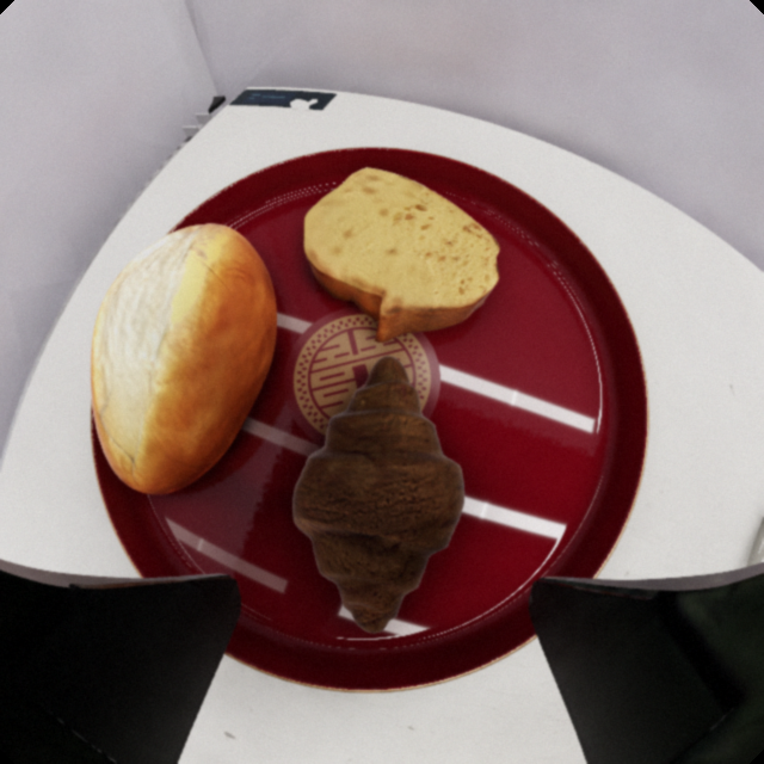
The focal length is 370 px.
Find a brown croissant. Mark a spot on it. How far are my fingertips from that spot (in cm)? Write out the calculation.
Where the fingertips would meet: pixel (381, 581), depth ≈ 8.7 cm
Brown croissant: pixel (389, 503), depth ≈ 11.9 cm
Forward = object depth - fingertip depth = 11.9 - 8.7 = 3.2 cm
Right of the fingertips ≈ 0.3 cm
Down from the fingertips ≈ -1.2 cm
Straight-line distance = sqrt(forward^2 + right^2 + down^2) = sqrt(3.2^2 + 0.3^2 + (-1.2)^2) = 3.4 cm
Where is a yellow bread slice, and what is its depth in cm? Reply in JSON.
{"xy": [412, 258], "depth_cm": 17.8}
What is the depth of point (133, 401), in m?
0.129
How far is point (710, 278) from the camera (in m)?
0.216
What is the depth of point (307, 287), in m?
0.199
